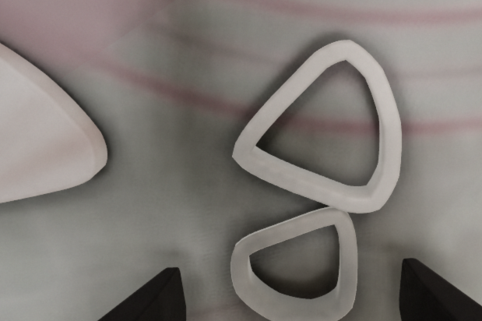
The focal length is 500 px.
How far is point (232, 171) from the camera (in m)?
0.12
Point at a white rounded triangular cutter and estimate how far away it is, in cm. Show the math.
Pixel: (279, 101)
Edge pixels: (279, 88), (394, 186)
Span in the image = sqrt((394 - 279)^2 + (186 - 88)^2) = 151 px
Real span ≈ 3.4 cm
Depth = focal length * real span / span in the image = 500 * 3.4 / 151 = 11.3 cm
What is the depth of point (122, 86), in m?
0.11
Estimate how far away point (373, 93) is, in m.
0.10
